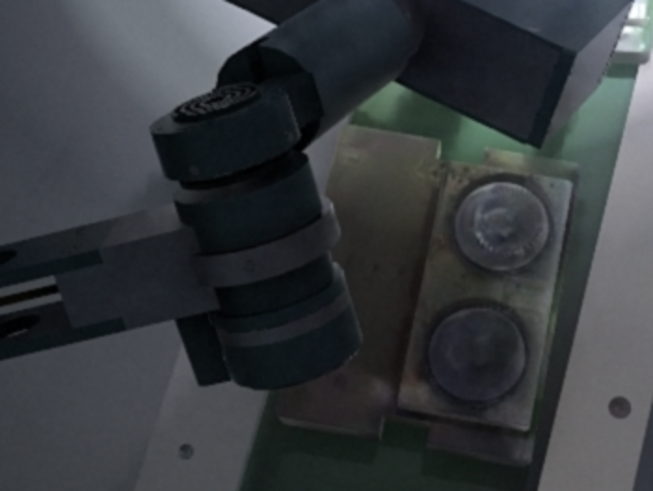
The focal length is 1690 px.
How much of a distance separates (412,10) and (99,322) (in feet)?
0.578

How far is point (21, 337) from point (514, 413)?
0.288 metres

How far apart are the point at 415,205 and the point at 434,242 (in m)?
0.027

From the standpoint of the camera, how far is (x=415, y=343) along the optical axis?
0.798m

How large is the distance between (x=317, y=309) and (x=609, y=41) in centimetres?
20.6

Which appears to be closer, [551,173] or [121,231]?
[121,231]

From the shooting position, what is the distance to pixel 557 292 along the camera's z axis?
0.811 metres

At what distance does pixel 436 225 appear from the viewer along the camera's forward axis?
2.682ft

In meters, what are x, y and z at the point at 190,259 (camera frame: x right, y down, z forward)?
(-0.043, 0.004, 0.550)

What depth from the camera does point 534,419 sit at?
2.595 ft

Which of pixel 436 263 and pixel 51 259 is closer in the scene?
pixel 51 259

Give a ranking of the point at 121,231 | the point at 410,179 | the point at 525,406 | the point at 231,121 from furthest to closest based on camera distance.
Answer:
the point at 410,179 > the point at 525,406 > the point at 121,231 > the point at 231,121

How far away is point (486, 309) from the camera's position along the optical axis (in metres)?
0.800

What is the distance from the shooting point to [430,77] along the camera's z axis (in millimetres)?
658

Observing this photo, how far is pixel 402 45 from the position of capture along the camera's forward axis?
0.625m

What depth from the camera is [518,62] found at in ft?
2.097

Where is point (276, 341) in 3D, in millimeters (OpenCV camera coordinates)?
(-16, 31, 550)
